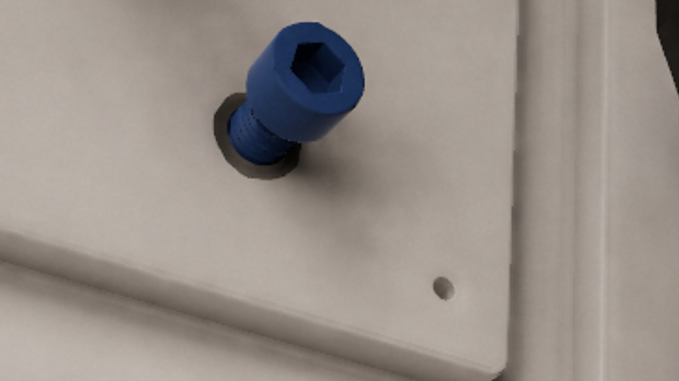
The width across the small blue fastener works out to 13 millimetres.
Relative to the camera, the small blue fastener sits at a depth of 219 millimetres.
